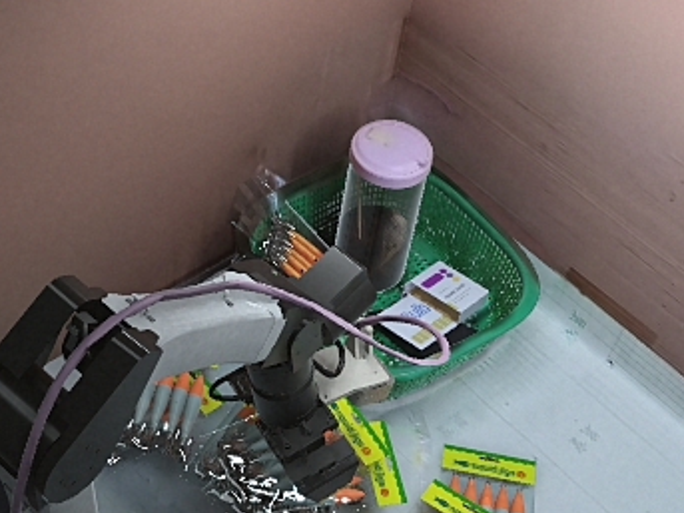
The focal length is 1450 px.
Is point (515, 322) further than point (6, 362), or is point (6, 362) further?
point (515, 322)

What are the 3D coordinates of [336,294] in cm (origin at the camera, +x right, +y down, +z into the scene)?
(-0.5, 3.2, 122.6)

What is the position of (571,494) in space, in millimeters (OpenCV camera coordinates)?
(236, 244, 1492)

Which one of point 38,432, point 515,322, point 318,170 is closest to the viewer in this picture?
point 38,432

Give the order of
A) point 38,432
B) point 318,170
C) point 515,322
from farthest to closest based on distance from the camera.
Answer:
point 318,170
point 515,322
point 38,432

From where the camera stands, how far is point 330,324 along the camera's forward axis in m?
1.240

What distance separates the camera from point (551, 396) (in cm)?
157.4

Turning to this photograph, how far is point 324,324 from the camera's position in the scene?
4.067 ft

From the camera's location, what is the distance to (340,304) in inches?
48.95

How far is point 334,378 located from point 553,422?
339mm

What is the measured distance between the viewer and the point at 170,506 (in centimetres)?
142.3

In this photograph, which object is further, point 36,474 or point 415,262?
point 415,262

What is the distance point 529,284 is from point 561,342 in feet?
0.356

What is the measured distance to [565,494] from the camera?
4.892ft

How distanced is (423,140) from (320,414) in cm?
36.2

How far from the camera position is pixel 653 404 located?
5.192ft

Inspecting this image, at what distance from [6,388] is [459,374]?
2.294 ft

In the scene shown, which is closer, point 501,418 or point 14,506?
point 14,506

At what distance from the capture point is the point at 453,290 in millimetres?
1613

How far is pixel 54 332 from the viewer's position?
976 mm

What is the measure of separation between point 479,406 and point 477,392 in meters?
0.018

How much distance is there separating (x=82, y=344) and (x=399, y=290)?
0.716 metres

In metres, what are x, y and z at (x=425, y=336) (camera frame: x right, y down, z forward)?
(0.090, 0.086, 1.562)
